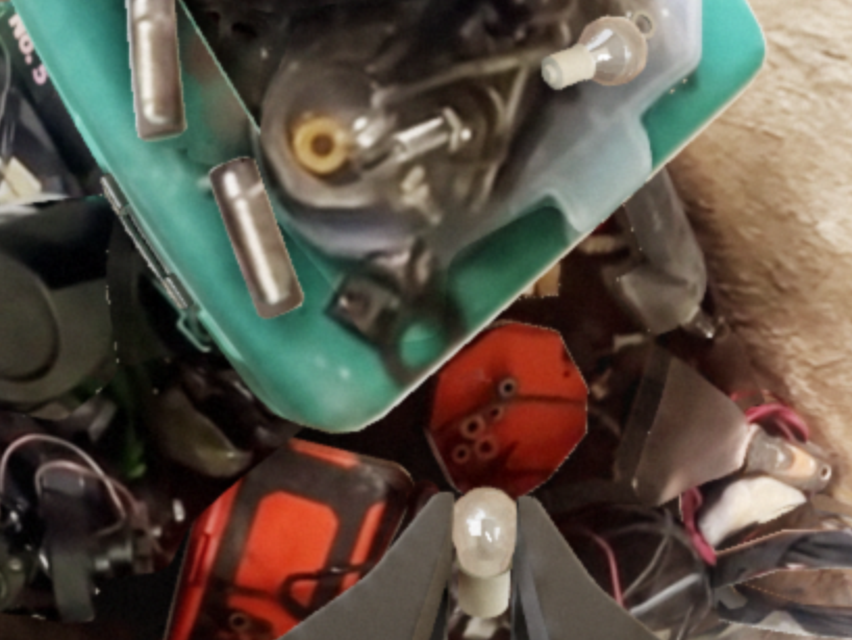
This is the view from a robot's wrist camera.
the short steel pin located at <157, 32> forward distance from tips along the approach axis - 5 centimeters
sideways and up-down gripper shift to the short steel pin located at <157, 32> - 7 centimeters left and 8 centimeters up
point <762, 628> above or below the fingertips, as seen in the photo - below
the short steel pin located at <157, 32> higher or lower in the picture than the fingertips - higher
